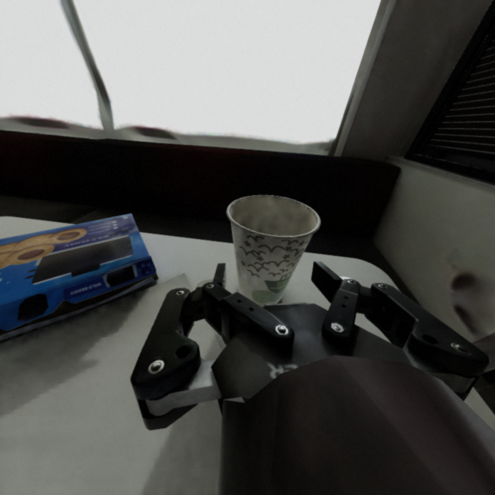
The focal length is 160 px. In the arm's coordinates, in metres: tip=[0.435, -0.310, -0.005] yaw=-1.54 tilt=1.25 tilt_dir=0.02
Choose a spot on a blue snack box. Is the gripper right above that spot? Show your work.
Blue snack box: at (107, 252)
Spot straight below the gripper: (261, 296)
Error right in the picture ≈ -0.191 m
Error up in the picture ≈ 0.045 m
Picture right, in the arm's axes = (cos(yaw), sin(yaw)) = (cos(-1.54), sin(-1.54)) = (0.031, -1.000)
Picture up, in the arm's axes = (-sin(yaw), cos(yaw)) = (1.000, 0.031)
Move = error right · picture right + error up · picture up = -0.191 · (0.031, -1.000) + 0.045 · (1.000, 0.031) = (0.039, 0.192) m
Target = tip + move = (0.435, -0.310) + (0.039, 0.192) = (0.474, -0.118) m
Distance to move = √(0.039² + 0.192²) = 0.196 m
Lined up (within 0.02 m)? 0.196 ≥ 0.02, so no
